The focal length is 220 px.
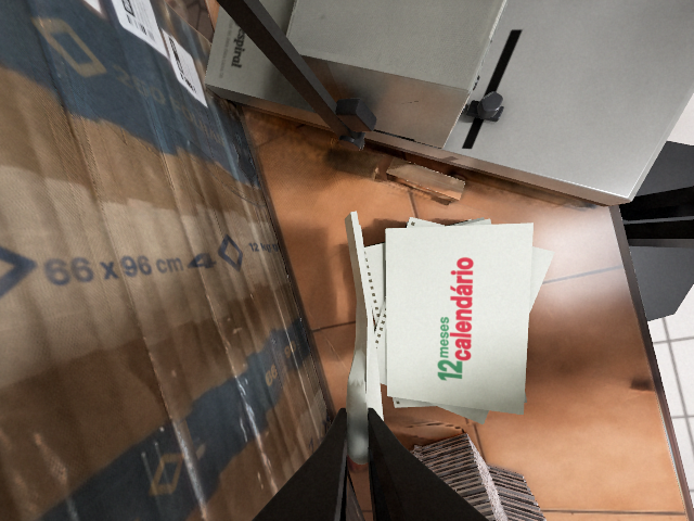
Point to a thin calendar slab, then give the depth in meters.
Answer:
(356, 399), 0.091 meters

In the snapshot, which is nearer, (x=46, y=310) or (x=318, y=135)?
(x=46, y=310)

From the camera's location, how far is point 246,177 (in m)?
0.329

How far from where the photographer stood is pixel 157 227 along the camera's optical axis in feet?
0.578

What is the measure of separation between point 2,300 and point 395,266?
0.254m

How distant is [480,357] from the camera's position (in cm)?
23.1

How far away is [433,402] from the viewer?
247 mm

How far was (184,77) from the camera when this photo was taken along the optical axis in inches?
10.08

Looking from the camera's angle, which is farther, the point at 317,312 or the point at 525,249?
the point at 317,312

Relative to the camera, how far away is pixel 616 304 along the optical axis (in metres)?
0.248

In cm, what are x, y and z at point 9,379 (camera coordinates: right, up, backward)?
(-14.6, -5.1, -9.4)

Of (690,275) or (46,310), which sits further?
(690,275)

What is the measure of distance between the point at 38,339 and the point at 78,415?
0.138 feet

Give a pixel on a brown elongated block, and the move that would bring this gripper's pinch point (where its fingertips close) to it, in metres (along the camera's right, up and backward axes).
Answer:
(441, 185), offset (0.109, 0.162, -0.162)

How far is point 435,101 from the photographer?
157 millimetres

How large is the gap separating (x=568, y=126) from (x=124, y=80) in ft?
1.278

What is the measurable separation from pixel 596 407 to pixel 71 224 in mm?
516

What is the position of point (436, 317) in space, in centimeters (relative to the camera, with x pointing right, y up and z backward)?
(9.7, -6.2, -23.8)

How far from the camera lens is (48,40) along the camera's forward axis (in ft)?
0.462
